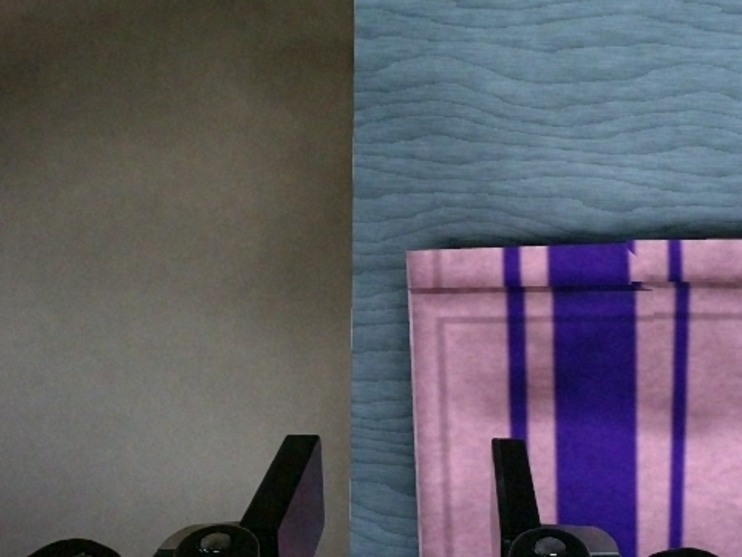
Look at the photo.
How much left-right adjustment before the fingers are lined up with pixel <563, 118> in centimeters? Round it. Tell me briefly. -> Approximately 4 cm to the right.
How far must you still advance to be level with pixel <563, 118> in centimeters? Round it. Tell me briefly. -> 5 cm in the pointing direction.
What move do the gripper fingers need, in their own frame, to reach pixel <388, 187> in centimeters? Round it. Reply in plain English. -> Should be 1 cm to the left, 5 cm up and 5 cm forward.
